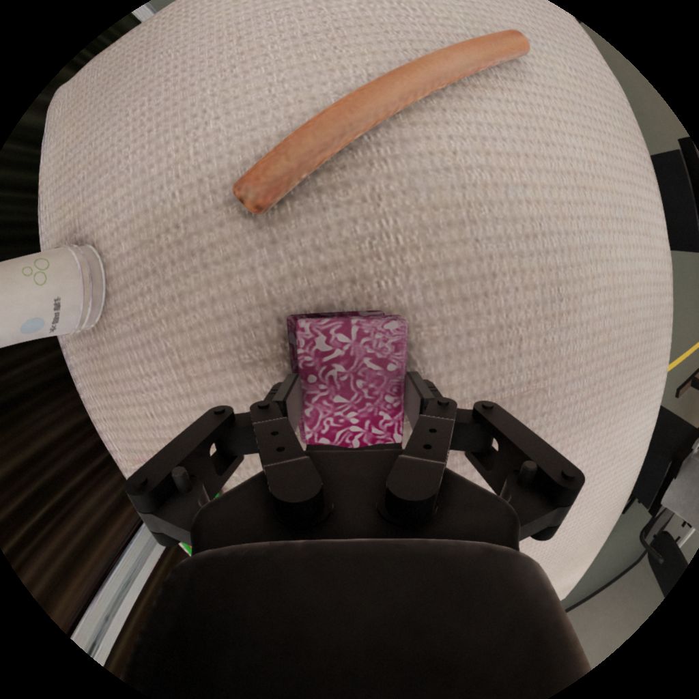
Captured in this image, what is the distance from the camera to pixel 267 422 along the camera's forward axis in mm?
88

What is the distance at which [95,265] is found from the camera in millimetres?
140

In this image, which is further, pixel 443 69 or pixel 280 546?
pixel 443 69

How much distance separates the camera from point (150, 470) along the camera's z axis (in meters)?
0.064

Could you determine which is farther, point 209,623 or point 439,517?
point 439,517

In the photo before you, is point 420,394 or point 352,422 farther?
point 352,422

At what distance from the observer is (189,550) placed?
0.202 meters

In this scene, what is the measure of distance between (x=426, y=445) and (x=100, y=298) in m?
0.237

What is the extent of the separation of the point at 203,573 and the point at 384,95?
0.181m

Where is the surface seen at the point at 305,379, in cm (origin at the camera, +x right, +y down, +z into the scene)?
(-2.4, 1.6, 15.1)

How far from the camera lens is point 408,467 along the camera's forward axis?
0.061m

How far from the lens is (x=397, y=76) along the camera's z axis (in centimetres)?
9.6

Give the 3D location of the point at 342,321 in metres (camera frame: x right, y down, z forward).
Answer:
(-0.004, -0.015, 0.143)

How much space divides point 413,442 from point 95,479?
1.400 ft

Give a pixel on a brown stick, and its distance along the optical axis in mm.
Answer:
[366,100], 102 mm

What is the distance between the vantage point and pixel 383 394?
0.152m

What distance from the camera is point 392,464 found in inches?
2.95

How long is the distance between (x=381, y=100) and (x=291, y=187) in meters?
0.069
